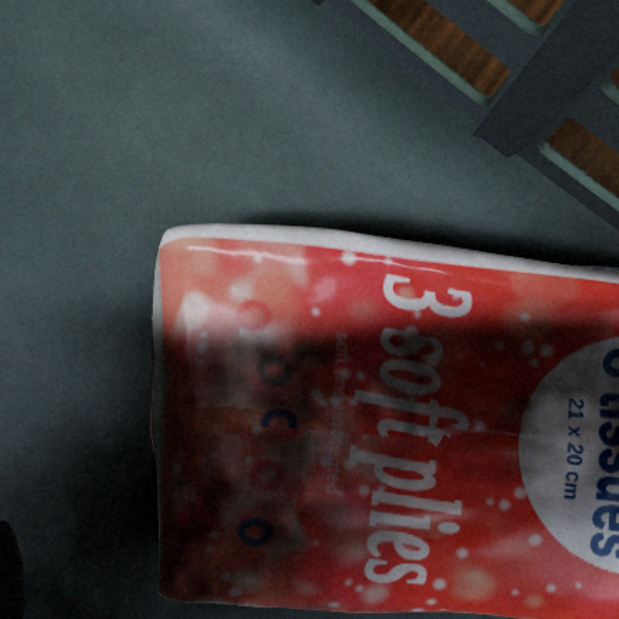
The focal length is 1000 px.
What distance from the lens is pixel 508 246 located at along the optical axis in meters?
0.163

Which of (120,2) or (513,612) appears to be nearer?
(513,612)

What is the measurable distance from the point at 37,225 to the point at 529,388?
0.270ft

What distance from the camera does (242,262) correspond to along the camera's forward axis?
0.437 ft

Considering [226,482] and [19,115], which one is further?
[19,115]

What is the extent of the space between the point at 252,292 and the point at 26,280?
4.7cm

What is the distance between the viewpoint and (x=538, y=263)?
133 millimetres

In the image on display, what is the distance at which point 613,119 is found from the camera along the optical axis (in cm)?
12.4

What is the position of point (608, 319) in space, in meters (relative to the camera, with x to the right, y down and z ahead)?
(0.039, 0.001, 0.131)

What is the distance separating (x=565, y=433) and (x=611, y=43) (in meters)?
0.051

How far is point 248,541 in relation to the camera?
137mm

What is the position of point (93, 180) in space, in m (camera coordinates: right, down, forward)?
(-0.034, -0.020, 0.164)

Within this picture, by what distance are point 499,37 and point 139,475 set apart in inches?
3.42

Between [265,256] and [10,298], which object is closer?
[265,256]

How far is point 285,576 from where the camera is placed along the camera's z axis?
13.7 centimetres

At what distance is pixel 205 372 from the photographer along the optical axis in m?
0.136

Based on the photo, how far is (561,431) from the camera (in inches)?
5.25
